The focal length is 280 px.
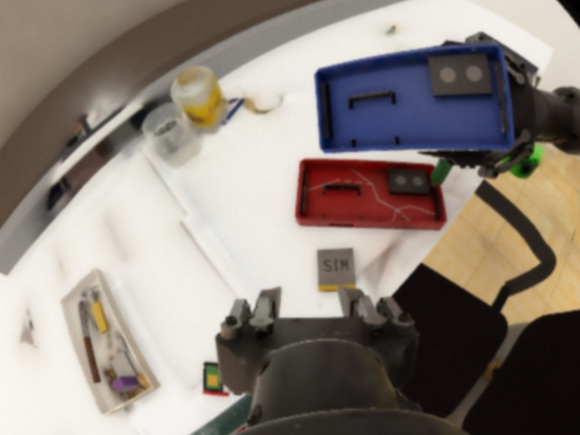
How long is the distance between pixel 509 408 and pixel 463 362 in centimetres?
17.4

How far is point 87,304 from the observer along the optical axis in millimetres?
291

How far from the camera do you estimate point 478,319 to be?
53.0 cm

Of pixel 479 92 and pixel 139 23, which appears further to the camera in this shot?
pixel 139 23

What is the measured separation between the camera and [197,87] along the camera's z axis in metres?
0.331

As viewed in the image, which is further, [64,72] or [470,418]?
[470,418]

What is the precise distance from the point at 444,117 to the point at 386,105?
53 millimetres

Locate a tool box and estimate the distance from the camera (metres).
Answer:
[114,344], 0.265 metres

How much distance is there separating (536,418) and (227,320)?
54.7 cm

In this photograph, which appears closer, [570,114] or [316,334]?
[316,334]

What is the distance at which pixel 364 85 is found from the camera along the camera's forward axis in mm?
229

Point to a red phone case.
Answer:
(322, 205)

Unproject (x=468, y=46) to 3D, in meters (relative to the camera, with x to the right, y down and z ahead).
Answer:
(0.135, -0.131, 0.153)

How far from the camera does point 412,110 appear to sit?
208 millimetres

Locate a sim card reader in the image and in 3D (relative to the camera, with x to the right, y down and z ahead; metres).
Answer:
(331, 261), at (0.042, 0.045, 0.281)

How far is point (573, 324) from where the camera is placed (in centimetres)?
31.9

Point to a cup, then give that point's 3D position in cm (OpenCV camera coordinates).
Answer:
[160, 135], at (-18.8, -12.0, 36.3)

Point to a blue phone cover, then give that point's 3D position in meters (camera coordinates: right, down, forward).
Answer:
(458, 94), at (0.131, -0.097, 0.175)

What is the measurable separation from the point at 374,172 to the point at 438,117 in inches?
5.46

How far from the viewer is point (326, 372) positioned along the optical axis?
0.067m

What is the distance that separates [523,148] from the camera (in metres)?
0.179

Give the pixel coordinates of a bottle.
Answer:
(197, 94)

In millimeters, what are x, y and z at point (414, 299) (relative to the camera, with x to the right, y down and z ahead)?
(288, 189, 579)
